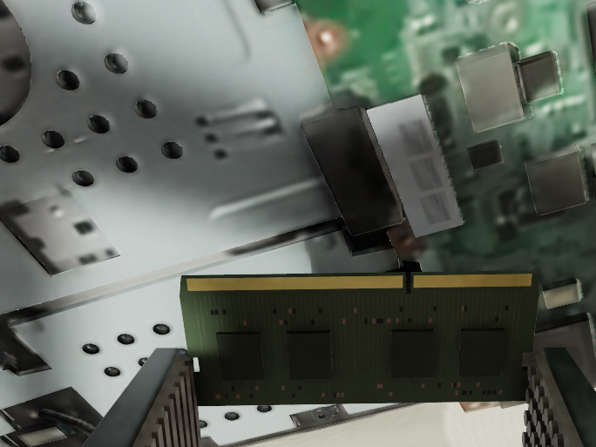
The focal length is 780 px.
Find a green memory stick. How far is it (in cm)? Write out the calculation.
Pixel: (362, 328)
Opposite edges: (185, 340), (534, 335)
Size in pixels = √((534 − 185)² + (340 − 335)²) = 349 px
Real size ≈ 6.7 cm
Depth = focal length × real size ÷ size in pixels = 780 × 6.7 ÷ 349 = 15.0 cm
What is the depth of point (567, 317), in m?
0.192
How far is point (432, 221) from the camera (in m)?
0.167
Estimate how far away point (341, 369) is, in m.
0.154
